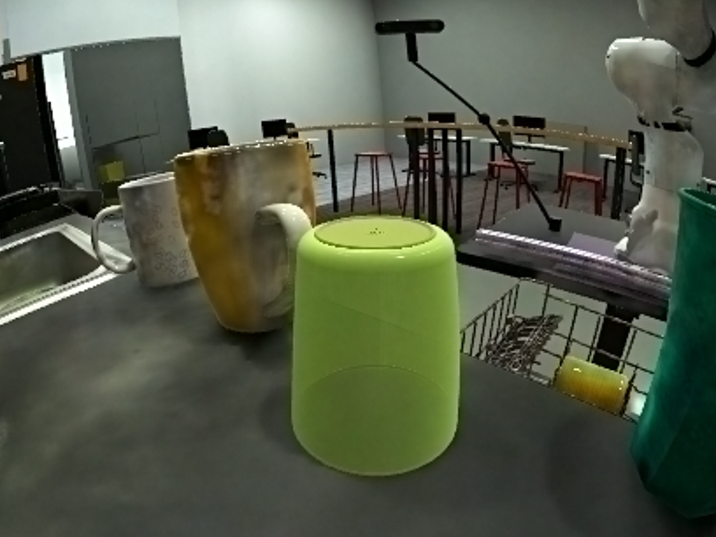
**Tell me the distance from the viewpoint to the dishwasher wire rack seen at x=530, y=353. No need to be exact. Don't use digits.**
forty-four centimetres

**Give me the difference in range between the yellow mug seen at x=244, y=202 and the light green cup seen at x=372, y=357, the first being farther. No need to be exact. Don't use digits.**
eight centimetres

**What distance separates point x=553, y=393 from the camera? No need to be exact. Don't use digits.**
eighteen centimetres

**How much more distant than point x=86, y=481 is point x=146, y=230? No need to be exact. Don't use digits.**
eighteen centimetres

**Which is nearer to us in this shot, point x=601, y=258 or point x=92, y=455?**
point x=92, y=455

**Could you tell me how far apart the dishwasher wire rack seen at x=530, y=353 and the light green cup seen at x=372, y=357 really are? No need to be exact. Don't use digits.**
thirty-eight centimetres

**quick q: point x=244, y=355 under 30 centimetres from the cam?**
yes

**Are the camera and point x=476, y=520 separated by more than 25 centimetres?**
no

